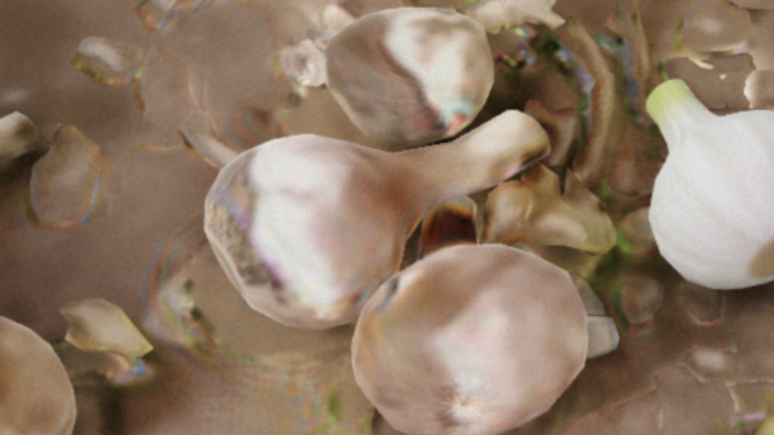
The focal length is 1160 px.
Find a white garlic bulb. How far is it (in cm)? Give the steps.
Location: (734, 179)
Endpoints: (740, 111), (745, 287)
Span in the image = sqrt((745 - 740)**2 + (287 - 111)**2) = 176 px
True span ~ 4.4 cm
Distance from the camera = focal length * true span / span in the image = 1160 * 4.4 / 176 = 29.0 cm
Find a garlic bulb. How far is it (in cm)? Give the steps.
Location: (405, 100)
Endpoints: (333, 94), (492, 55)
Span in the image = sqrt((492 - 333)**2 + (94 - 55)**2) = 164 px
True span ~ 4.7 cm
Distance from the camera = focal length * true span / span in the image = 1160 * 4.7 / 164 = 33.2 cm
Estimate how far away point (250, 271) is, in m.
0.291
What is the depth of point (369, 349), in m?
0.280
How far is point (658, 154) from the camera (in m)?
0.339
